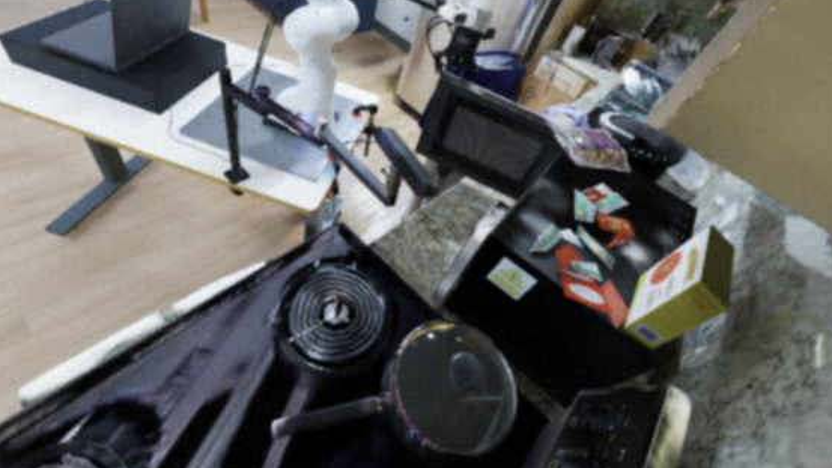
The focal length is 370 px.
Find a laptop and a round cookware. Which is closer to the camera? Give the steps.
Laptop: at (155, 26), depth: about 115.0 cm
Round cookware: at (459, 373), depth: about 54.0 cm
Comparison: 54.0 < 115.0
Closer to the camera: round cookware
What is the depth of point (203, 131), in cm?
114.1
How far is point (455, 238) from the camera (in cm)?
99.5
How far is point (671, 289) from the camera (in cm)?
51.9
